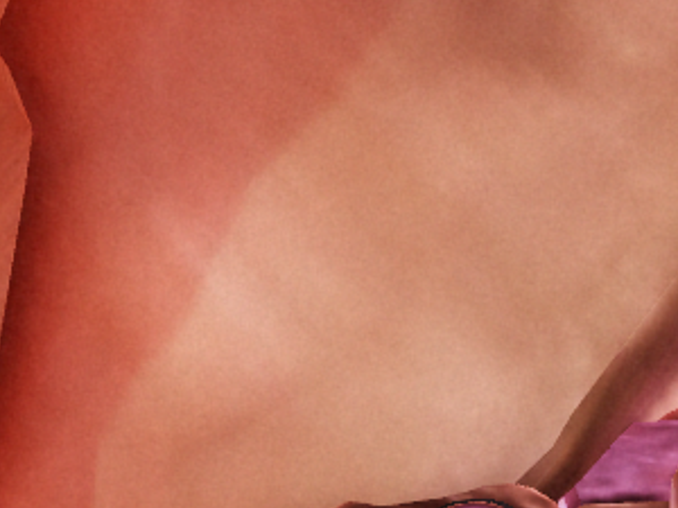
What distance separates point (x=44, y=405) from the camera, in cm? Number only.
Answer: 12.7
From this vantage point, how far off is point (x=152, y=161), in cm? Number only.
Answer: 13.0
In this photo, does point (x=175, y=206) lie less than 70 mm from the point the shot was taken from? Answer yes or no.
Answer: no
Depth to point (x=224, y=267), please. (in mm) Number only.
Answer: 127
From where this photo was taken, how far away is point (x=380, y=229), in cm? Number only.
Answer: 12.8
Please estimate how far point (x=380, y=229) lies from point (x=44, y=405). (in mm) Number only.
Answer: 23
